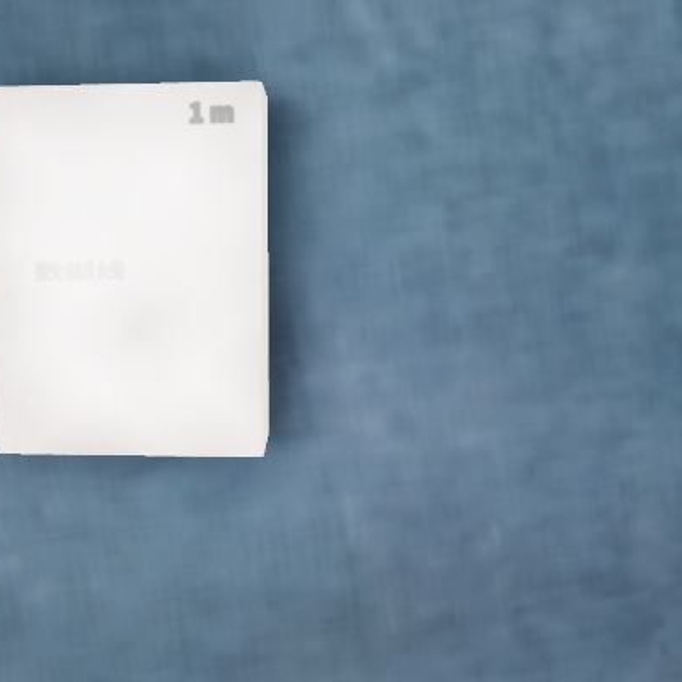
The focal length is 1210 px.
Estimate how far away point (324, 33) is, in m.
0.262
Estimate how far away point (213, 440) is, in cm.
24.3
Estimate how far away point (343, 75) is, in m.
0.262
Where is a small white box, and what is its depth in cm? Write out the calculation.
Pixel: (74, 335)
Endpoints: (126, 83), (126, 455)
Span in the image = 455 - 83 = 372 px
Actual span ~ 7.4 cm
Depth = focal length * actual span / span in the image = 1210 * 7.4 / 372 = 24.1 cm
